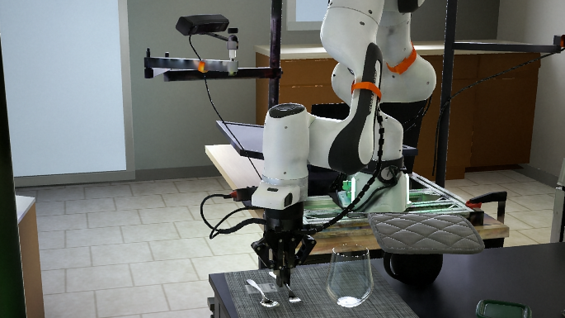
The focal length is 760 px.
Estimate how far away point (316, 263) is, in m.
1.890
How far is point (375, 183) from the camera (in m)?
1.918
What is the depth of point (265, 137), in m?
1.418
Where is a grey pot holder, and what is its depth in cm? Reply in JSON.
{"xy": [435, 240], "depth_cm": 148.5}
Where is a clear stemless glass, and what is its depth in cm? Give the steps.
Location: (355, 261)
Opposite edges: (349, 244), (349, 307)
Span in the image = 307 − 244 = 63 px
Actual span ≈ 12.2 cm
Depth = focal length × actual span ÷ span in the image = 760 × 12.2 ÷ 63 = 147.2 cm
